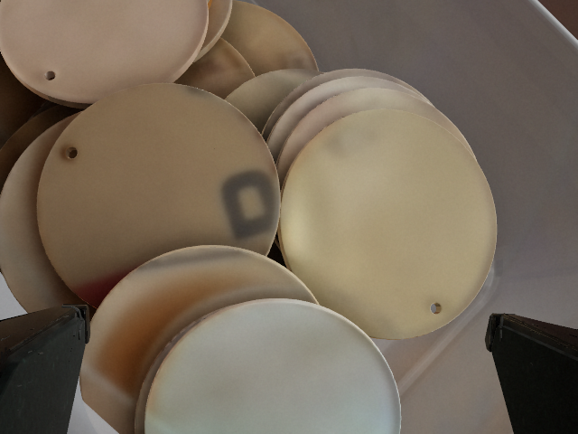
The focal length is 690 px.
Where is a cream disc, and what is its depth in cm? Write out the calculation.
Location: (367, 253)
Endpoints: (294, 159), (483, 282)
Size in the image = √((483 − 294)² + (282 − 159)²) = 225 px
Real size ≈ 4.8 cm
Depth = focal length × real size ÷ size in the image = 690 × 4.8 ÷ 225 = 14.7 cm
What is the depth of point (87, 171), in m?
0.139
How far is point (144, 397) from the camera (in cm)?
13.1
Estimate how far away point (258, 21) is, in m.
0.176
